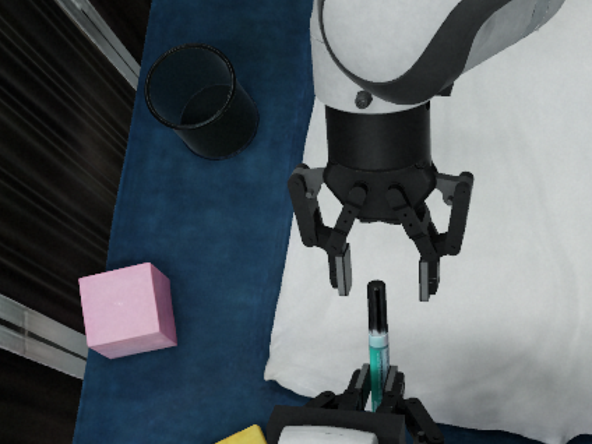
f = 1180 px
**depth from camera for the pink cube
Measure in millimetres.**
It's 1111mm away.

**is the pink cube over 200mm wide
Answer yes or no.**
no

